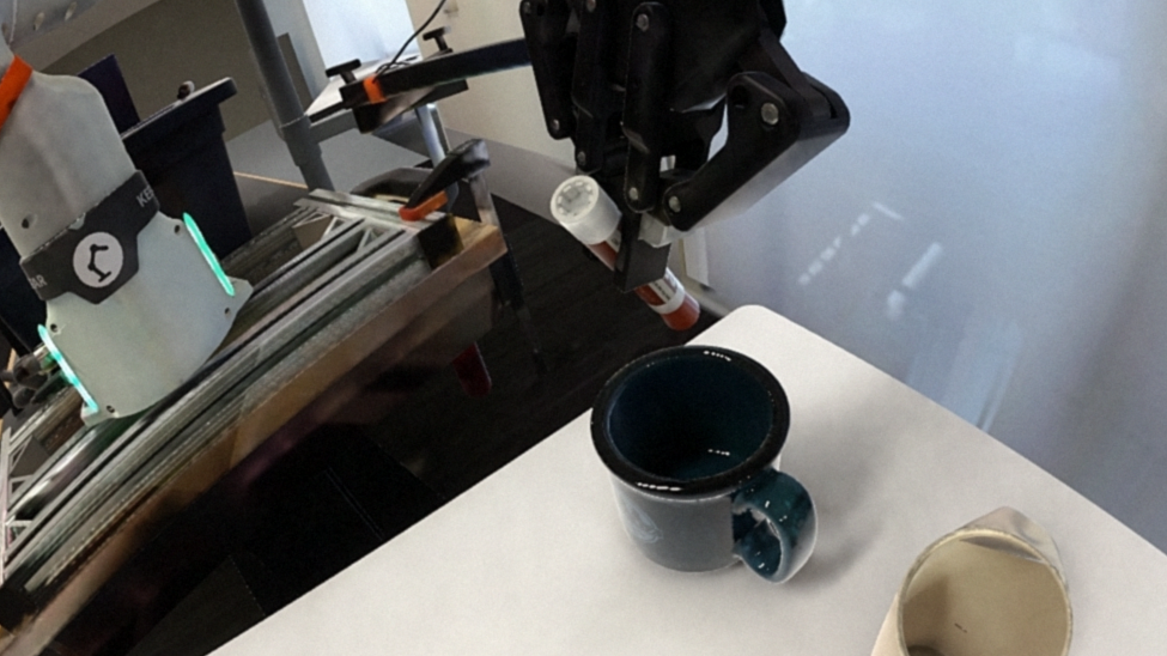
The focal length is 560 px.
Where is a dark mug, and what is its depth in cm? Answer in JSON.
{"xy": [681, 459], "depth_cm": 35.8}
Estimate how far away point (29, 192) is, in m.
0.220
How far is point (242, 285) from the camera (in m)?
0.408
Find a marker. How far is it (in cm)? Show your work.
Pixel: (584, 200)
Edges: (559, 185), (620, 241)
Span in the image = sqrt((620 - 559)^2 + (241 - 185)^2) = 83 px
Actual span: about 3.0 cm
Depth = focal length * actual span / span in the image = 560 * 3.0 / 83 = 20.2 cm
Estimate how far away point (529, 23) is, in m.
0.184
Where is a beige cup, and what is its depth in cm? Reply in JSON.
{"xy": [956, 612], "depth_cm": 21.8}
